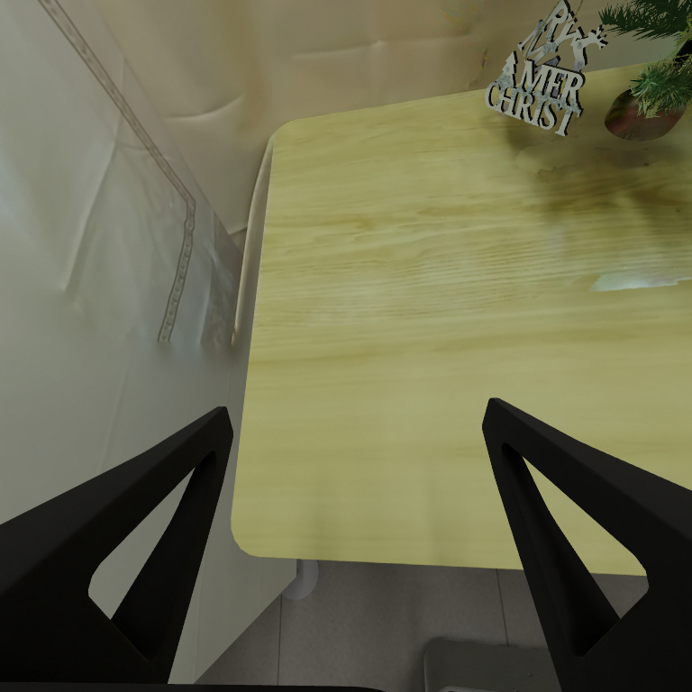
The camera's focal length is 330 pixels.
what depth is the small green artificial tree at pixel [669, 87] at
Roughly is fine. Use a full sentence. The small green artificial tree at pixel [669, 87] is at a depth of 27 cm.
How far away does the spot at [591, 607] sit from the point where this was shot? Roughly is fine. Use a full sentence. The spot at [591, 607] lies at roughly 8 cm from the camera.
Does the spot at [541, 455] fall at a range of less than 10 cm from the camera? Yes
Less than 37 cm between the lens and the spot at [440, 683]? No
Which is nearest the camera out of the spot at [481, 605] and the spot at [591, 486]? Use a full sentence. Weighing the spot at [481, 605] against the spot at [591, 486] for camera distance, the nearer is the spot at [591, 486].
Along the viewing direction, how far away is the spot at [625, 473]? Roughly is fine. Use a full sentence. From where the picture was taken, the spot at [625, 473] is about 6 cm away.
